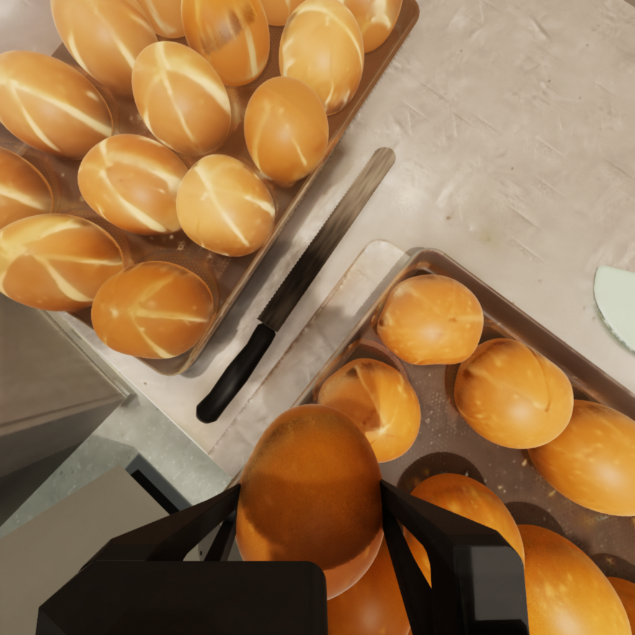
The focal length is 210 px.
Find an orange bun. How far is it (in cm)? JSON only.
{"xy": [294, 512], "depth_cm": 10.1}
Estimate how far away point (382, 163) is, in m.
0.27
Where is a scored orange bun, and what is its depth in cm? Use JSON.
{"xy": [508, 391], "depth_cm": 18.5}
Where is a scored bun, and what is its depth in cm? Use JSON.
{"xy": [134, 173], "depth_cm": 20.3}
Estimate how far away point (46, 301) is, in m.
0.21
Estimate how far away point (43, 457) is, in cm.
83.1
